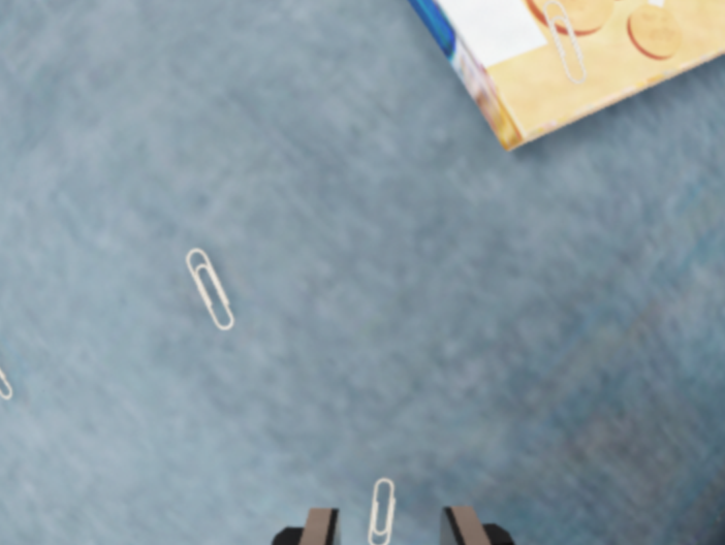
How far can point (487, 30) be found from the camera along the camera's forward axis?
0.522 ft

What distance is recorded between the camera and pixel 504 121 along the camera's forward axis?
0.558ft

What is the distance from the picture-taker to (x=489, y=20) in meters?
0.16

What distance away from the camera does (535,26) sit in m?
0.16

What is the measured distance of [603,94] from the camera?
0.522 ft

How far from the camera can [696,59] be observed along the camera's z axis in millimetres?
159

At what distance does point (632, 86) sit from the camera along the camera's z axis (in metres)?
0.16

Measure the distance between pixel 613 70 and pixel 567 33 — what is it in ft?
0.06

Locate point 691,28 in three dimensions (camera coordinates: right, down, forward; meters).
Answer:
(0.116, -0.083, 0.158)

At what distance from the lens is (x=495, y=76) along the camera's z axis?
0.523 ft

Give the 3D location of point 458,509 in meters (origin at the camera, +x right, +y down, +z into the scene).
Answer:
(0.022, 0.054, 0.119)

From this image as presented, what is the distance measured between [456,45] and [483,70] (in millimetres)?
16

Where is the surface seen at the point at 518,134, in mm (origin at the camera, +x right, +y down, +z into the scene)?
(49, -42, 166)

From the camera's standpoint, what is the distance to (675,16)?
0.520 ft
